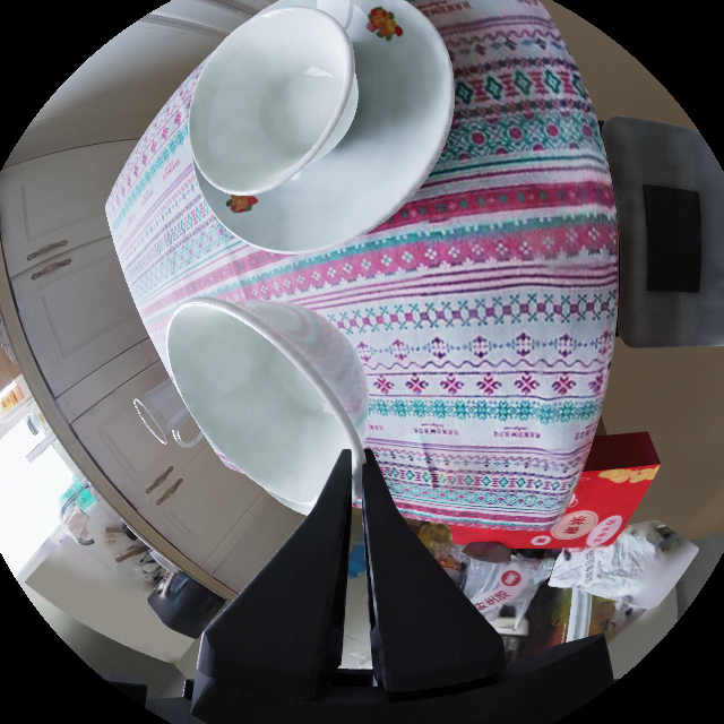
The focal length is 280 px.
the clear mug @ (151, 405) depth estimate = 29.5 cm
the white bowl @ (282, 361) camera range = 14.9 cm
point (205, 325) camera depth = 10.9 cm
